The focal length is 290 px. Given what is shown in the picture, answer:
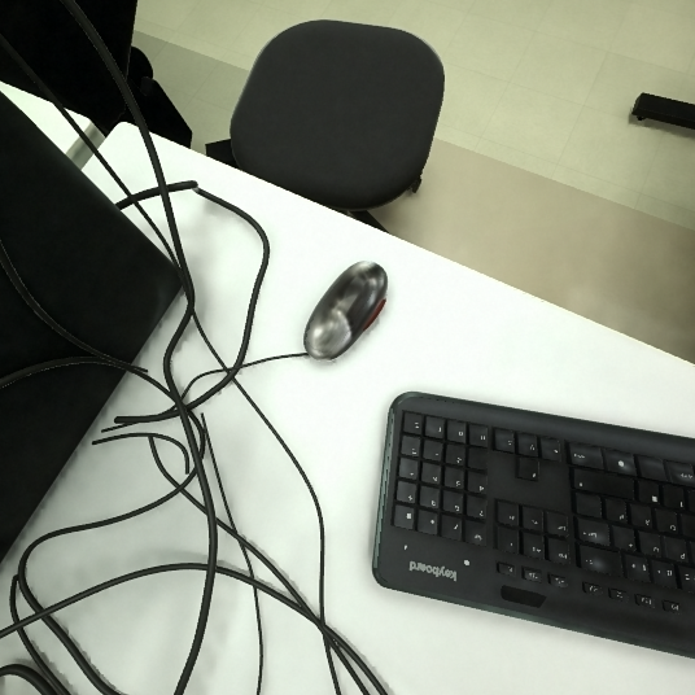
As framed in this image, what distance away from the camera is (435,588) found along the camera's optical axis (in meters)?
0.231

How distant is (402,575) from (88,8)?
0.813m

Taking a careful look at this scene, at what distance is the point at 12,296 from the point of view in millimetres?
172

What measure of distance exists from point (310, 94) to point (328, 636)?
92.8 centimetres

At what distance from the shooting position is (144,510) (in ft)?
0.851

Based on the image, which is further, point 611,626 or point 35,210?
point 611,626

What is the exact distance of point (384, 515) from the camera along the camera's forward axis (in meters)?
0.245

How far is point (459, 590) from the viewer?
23.1 centimetres

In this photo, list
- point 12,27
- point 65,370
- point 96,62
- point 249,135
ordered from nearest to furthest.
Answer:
point 65,370 < point 12,27 < point 96,62 < point 249,135

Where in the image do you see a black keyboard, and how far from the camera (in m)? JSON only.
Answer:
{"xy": [527, 554], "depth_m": 0.238}

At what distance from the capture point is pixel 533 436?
0.876 feet

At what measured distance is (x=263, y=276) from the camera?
12.52 inches

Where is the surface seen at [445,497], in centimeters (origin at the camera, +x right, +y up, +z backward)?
(7.8, -12.4, -24.7)

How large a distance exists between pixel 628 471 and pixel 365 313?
256 mm

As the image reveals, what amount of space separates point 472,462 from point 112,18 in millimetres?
794

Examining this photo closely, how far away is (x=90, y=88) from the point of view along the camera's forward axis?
1.460ft

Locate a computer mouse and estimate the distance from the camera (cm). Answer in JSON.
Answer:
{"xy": [331, 314], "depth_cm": 27.2}

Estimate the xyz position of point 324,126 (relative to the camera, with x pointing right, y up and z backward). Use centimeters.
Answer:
(-5.7, 49.1, -64.5)

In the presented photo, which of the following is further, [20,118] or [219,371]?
[219,371]
